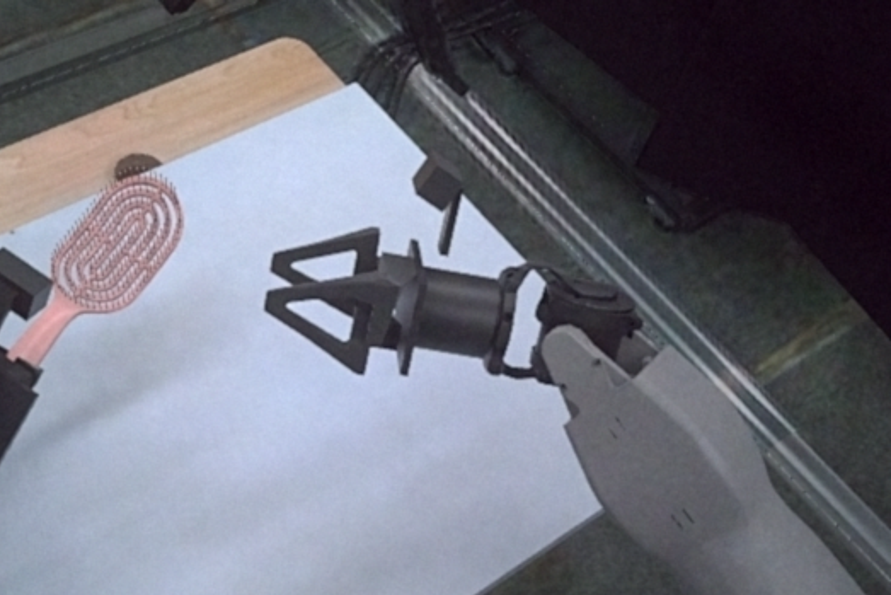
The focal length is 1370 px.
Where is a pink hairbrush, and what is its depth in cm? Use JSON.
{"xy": [28, 346], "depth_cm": 101.3}
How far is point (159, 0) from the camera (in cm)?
228.6
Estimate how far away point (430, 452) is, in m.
1.15
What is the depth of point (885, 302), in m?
2.01
